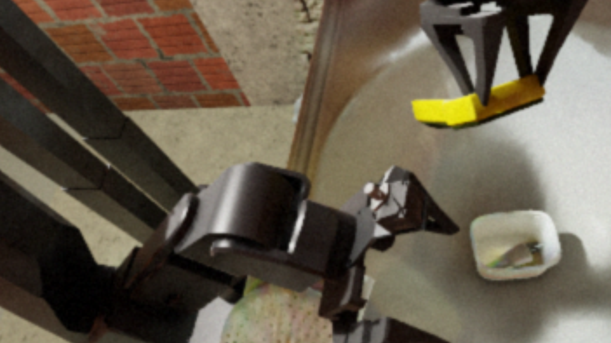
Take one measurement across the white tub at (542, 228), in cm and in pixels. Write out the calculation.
True size ≈ 12.2 cm
Edges: (473, 249), (558, 240)
Size in pixels = √((558 − 473)² + (249 − 240)²) = 85 px
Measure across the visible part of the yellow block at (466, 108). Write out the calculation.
True size ≈ 11.1 cm
Edges: (417, 120), (544, 91)
Size in pixels = √((544 − 417)² + (120 − 91)²) = 130 px
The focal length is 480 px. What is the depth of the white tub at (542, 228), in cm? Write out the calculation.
Distance = focal length × true size / size in pixels = 480 × 12.2 / 85 = 68.9 cm
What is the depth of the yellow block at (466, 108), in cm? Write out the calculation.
Distance = focal length × true size / size in pixels = 480 × 11.1 / 130 = 41.0 cm
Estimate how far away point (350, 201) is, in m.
0.415
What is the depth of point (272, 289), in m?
0.465
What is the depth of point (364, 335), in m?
0.354
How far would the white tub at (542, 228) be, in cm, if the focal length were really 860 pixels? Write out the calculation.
Distance = focal length × true size / size in pixels = 860 × 12.2 / 85 = 123.4 cm
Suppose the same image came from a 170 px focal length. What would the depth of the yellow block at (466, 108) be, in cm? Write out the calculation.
Distance = focal length × true size / size in pixels = 170 × 11.1 / 130 = 14.5 cm
